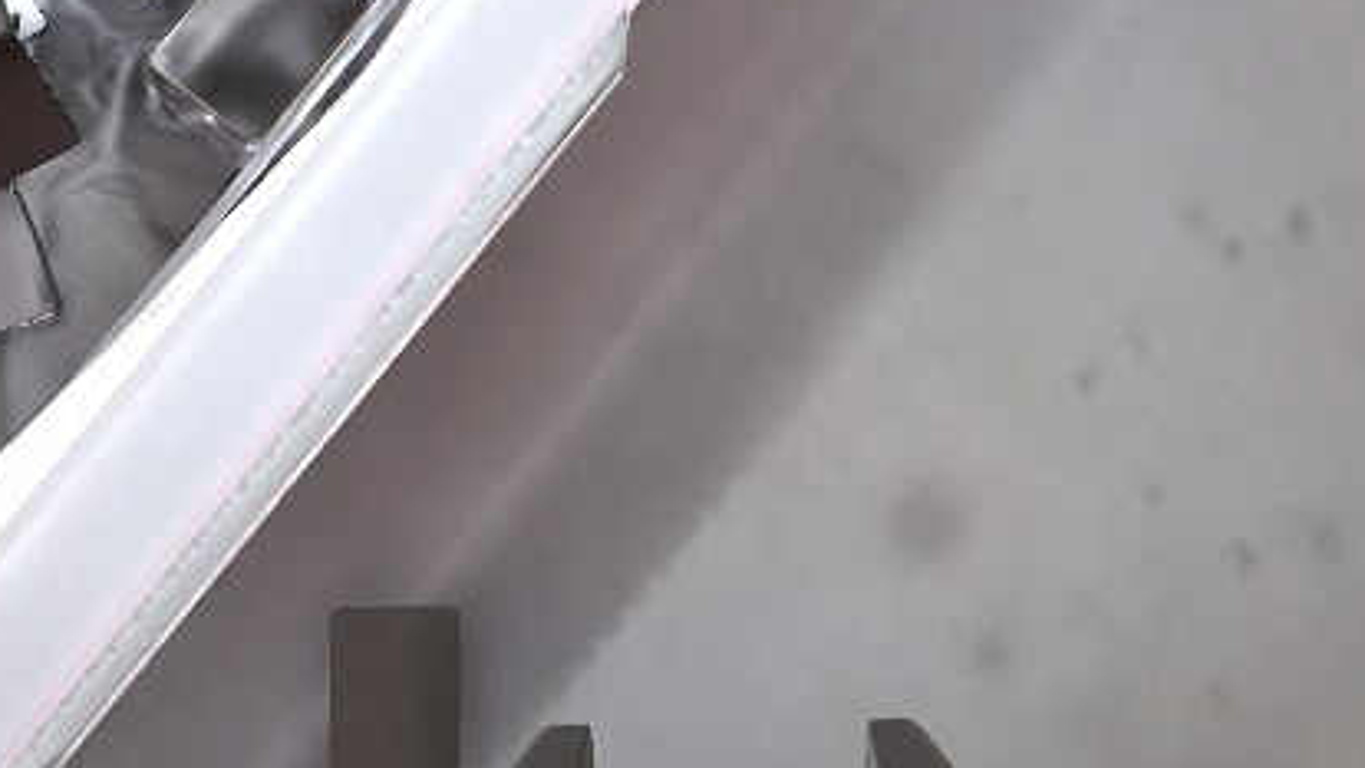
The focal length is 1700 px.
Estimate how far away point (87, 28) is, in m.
0.168
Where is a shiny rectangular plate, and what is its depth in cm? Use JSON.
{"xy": [219, 60], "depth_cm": 16.8}
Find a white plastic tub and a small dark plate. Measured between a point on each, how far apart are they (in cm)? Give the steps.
White plastic tub: at (87, 624), depth ≈ 12.1 cm
Small dark plate: at (390, 703), depth ≈ 18.1 cm
Gap in the image plane ≈ 2.2 cm
Depth gap = 18.1 - 12.1 = 6.0 cm
Distance = sqrt(gap in the image plane^2 + depth gap^2) = sqrt(2.2^2 + 6.0^2) = 6.4 cm
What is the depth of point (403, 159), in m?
0.123
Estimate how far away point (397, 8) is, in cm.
18.2
